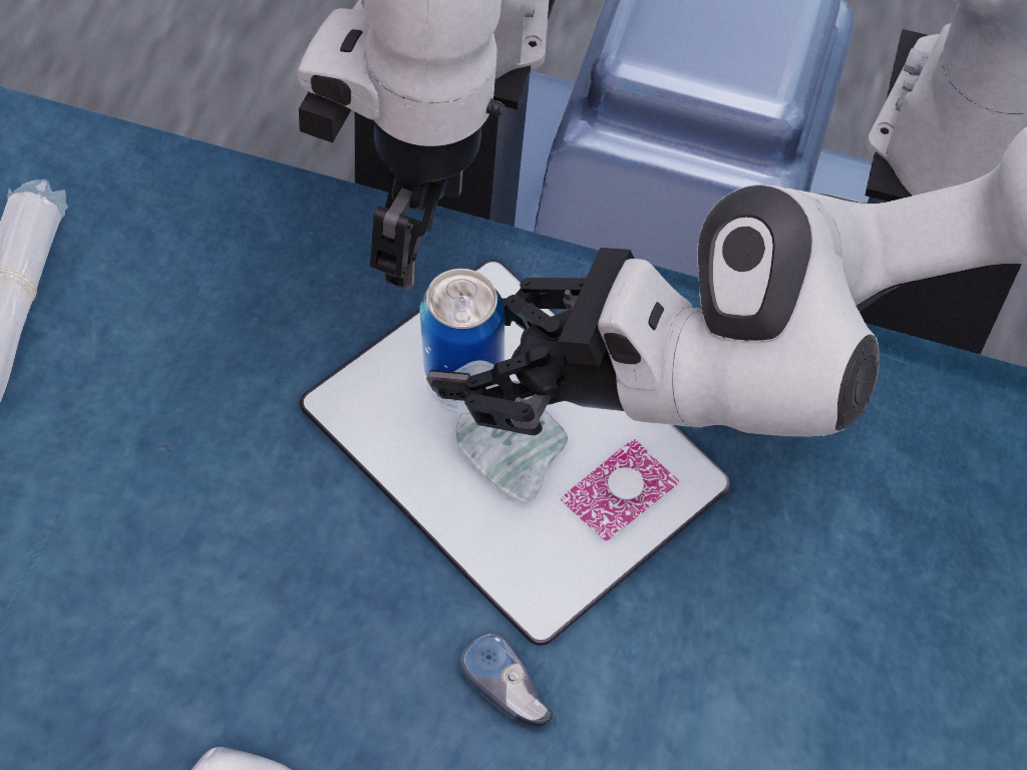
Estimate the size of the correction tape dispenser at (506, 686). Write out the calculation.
Physical span ~ 8.4 cm
Edges: (473, 641), (536, 726)
Span in the image = sqrt((536 - 473)**2 + (726 - 641)**2) = 106 px
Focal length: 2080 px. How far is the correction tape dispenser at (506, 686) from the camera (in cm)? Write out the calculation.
Distance from the camera = focal length * physical span / span in the image = 2080 * 8.4 / 106 = 164.8 cm
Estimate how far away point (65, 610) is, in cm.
163.1
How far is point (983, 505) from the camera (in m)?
1.732
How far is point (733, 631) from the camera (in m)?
1.656
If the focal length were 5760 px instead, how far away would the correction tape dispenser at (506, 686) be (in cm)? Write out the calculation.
Distance from the camera = focal length * physical span / span in the image = 5760 * 8.4 / 106 = 456.5 cm
